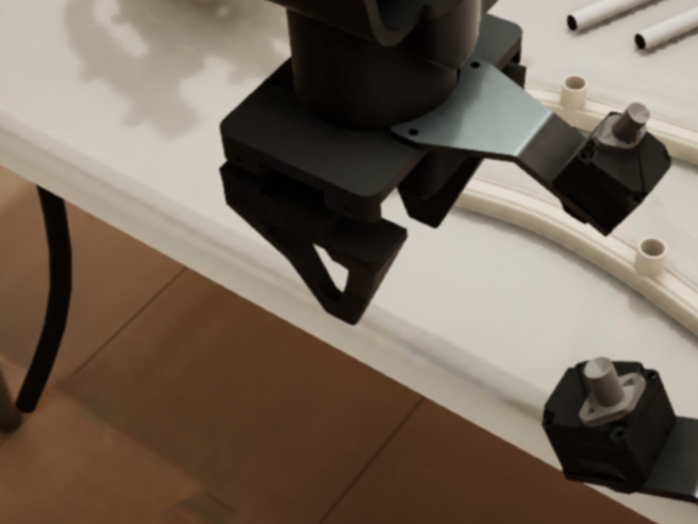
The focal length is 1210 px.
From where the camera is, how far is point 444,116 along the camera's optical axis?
404 millimetres

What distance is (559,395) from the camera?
0.326 metres

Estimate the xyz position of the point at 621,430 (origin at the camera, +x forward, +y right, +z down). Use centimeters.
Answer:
(31.0, 7.0, 4.3)

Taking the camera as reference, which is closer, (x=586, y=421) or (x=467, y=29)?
(x=586, y=421)

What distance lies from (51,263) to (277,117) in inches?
39.88

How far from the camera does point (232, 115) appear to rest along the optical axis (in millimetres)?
415

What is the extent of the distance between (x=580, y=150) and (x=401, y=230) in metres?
0.071

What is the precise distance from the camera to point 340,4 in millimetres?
353

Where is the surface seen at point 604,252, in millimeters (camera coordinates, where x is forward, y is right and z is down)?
(600, 127, -5)

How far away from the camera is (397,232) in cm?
41.4

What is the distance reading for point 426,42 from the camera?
375 mm

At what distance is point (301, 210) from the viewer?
1.358 ft

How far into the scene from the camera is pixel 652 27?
71.7 cm

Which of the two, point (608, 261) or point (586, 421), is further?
point (608, 261)

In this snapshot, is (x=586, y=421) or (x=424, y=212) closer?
(x=586, y=421)

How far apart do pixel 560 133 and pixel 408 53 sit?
0.192 feet

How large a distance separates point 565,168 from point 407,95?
0.187 feet
